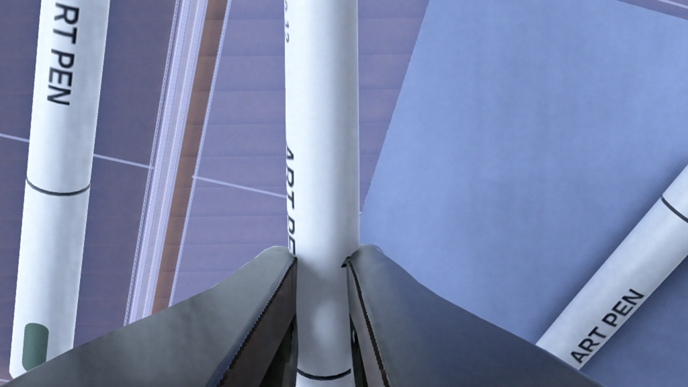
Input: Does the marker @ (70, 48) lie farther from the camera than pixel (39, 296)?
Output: Nope.
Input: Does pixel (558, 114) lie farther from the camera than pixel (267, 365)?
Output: Yep.
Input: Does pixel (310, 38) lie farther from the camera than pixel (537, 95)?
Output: Nope.
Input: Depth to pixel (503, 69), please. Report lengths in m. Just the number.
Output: 0.146
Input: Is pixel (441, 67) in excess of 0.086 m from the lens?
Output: Yep.
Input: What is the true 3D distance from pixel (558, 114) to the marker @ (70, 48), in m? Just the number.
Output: 0.095
